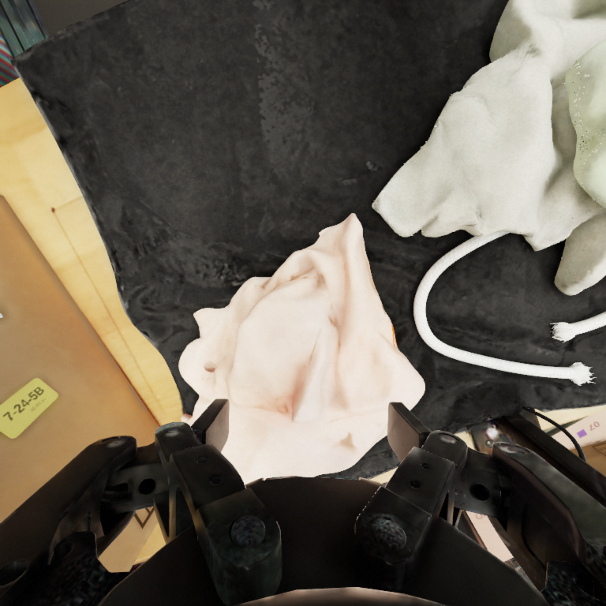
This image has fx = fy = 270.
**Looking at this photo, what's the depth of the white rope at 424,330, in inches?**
11.5 in

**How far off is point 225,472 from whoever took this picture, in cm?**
6.6 cm

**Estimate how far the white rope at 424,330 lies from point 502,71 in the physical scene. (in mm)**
244 mm

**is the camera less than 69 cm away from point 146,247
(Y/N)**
Y

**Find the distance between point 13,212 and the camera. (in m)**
0.302 m

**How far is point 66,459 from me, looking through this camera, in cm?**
23.0 cm

